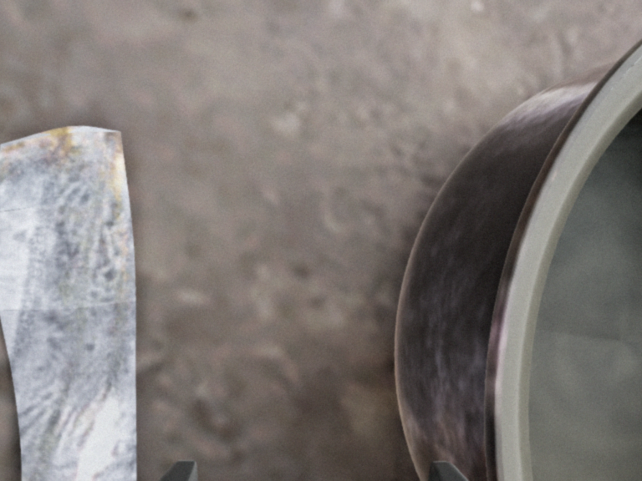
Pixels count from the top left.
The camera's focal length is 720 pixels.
Question: How far off is the spot at pixel (85, 410) from whoever took this picture?
A. 0.367 metres
B. 0.178 metres
Answer: B

Question: dist the spot at pixel (477, 272) to the spot at pixel (102, 414)?
A. 0.200 metres
B. 0.050 metres
C. 0.100 metres
Answer: C

Question: Depth of the spot at pixel (102, 414) from the viewer?
A. 0.104 metres
B. 0.308 metres
C. 0.530 metres
D. 0.179 metres
Answer: D

Question: Which sits further from the lens, the spot at pixel (102, 411) or the spot at pixel (592, 86)?
A. the spot at pixel (592, 86)
B. the spot at pixel (102, 411)
Answer: B

Question: From the camera, how far is the spot at pixel (542, 180)?
A. 0.914 metres
B. 0.228 metres
C. 0.114 metres
D. 0.457 metres
Answer: C

Question: Which object, the spot at pixel (477, 272) or the spot at pixel (78, 189), has more distance to the camera?
A. the spot at pixel (477, 272)
B. the spot at pixel (78, 189)
Answer: B

Question: Estimate the true distance between the spot at pixel (78, 189) and the spot at pixel (102, 411).
A. 0.055 metres
B. 0.029 metres
Answer: A

